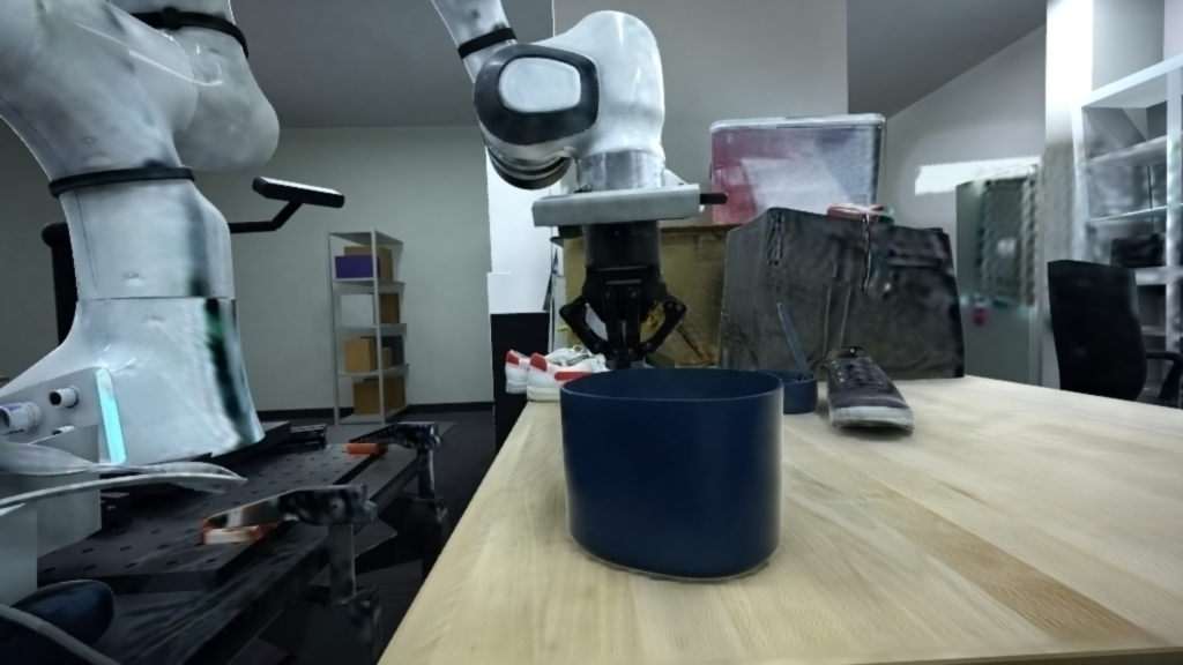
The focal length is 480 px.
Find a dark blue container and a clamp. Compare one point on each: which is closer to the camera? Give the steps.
Dark blue container: pixel (693, 509), depth: about 24.2 cm
Clamp: pixel (415, 533), depth: about 54.4 cm
Compare the depths: 24.2 < 54.4
Answer: dark blue container
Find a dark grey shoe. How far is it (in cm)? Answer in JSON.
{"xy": [862, 388], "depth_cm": 54.7}
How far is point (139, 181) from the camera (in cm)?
39.3
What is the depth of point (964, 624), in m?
0.209
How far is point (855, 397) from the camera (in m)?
0.521
